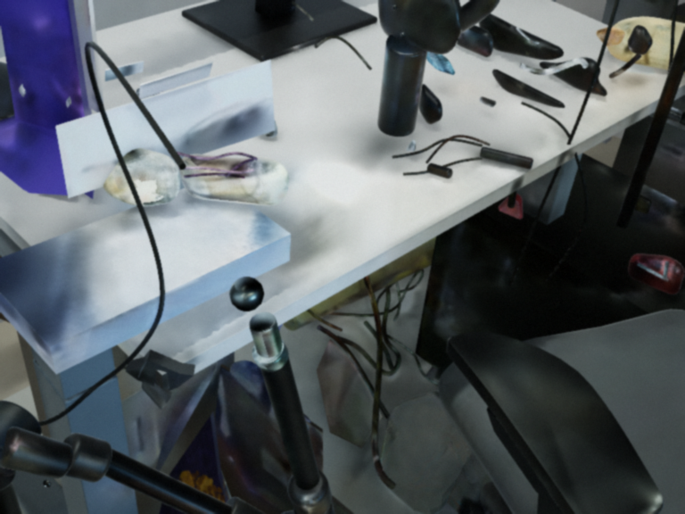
Input: Which object has the greater depth, the surface at x=47, y=39 or the surface at x=626, y=291?
a) the surface at x=47, y=39
b) the surface at x=626, y=291
Output: b) the surface at x=626, y=291
Input: Let me know the depth of the surface at x=470, y=13.
a) 16.6 in
b) 31.5 in
Output: b) 31.5 in
Input: What's the camera depth reading for the surface at x=309, y=412?
a) 142.6 in
b) 66.2 in
Output: b) 66.2 in
Input: From where this photo was taken, how far away is the surface at x=495, y=99?
a) 18.6 in
b) 8.5 in
c) 41.0 in
Output: c) 41.0 in
Input: What's the depth to the surface at x=184, y=154?
a) 9.2 in
b) 27.9 in
c) 48.6 in
d) 16.0 in
Output: b) 27.9 in
Input: How far does the surface at x=200, y=408 lie from the point of view of this shot?
a) 8.0 in
b) 28.2 in
c) 53.2 in
d) 15.0 in
Output: c) 53.2 in
Input: Judging from the image, how far is the surface at x=47, y=39 from the surface at x=495, y=99?
a) 165.0 in
b) 42.1 in
c) 83.3 in
d) 21.3 in
Output: d) 21.3 in
